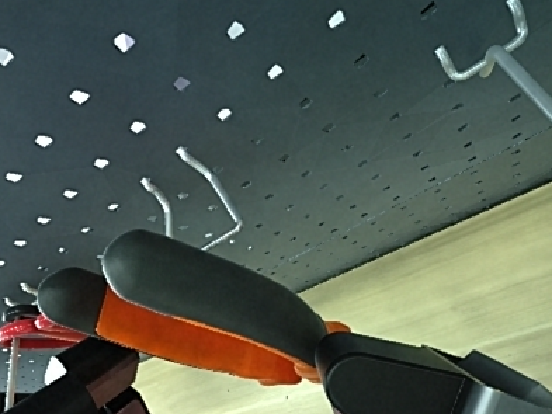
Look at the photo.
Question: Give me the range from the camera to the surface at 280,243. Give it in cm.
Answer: 29.2 centimeters.

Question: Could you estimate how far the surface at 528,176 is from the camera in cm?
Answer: 34.0 centimeters.

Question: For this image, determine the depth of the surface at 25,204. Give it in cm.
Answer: 14.9 centimeters.

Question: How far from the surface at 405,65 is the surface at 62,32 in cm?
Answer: 13.0 centimeters.

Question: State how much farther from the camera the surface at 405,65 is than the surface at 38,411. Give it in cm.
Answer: 10.5 centimeters.

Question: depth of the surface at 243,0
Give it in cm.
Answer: 11.6 centimeters.

